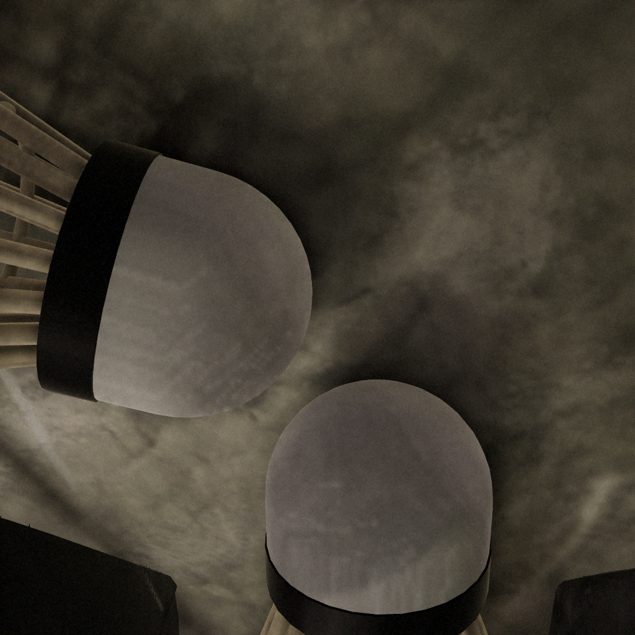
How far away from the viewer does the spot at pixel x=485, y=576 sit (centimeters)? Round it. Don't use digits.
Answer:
Nine centimetres
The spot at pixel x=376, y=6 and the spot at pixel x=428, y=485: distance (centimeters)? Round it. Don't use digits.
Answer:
Five centimetres
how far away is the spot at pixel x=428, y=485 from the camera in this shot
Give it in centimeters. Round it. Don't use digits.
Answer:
Eight centimetres
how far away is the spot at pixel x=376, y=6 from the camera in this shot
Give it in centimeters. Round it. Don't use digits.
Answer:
Seven centimetres
